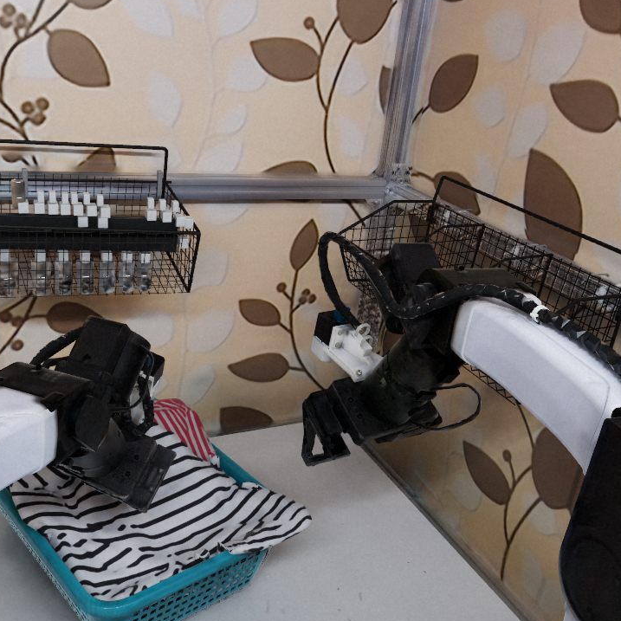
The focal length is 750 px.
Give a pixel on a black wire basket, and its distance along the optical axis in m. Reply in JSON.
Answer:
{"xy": [188, 287], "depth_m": 0.927}

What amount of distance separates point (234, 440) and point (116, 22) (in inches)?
24.97

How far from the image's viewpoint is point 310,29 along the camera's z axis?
1045mm

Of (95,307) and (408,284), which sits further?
(95,307)

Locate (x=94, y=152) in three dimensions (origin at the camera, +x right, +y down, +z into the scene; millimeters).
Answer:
(-281, -206, 978)

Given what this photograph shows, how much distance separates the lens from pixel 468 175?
103.8cm

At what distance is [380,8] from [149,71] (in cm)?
35.1

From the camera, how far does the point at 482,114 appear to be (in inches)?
39.46

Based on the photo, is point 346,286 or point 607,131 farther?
point 346,286

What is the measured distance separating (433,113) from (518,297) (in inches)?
24.88

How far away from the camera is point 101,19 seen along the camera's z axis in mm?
920

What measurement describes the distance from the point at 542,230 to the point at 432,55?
335mm

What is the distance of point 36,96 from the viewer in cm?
92.1

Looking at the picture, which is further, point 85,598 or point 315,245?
point 315,245

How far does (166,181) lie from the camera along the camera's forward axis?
1004 millimetres

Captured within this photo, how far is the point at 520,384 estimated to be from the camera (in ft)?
1.69

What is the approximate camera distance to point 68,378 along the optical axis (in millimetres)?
593

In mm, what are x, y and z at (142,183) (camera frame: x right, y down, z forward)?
(-222, -168, 989)
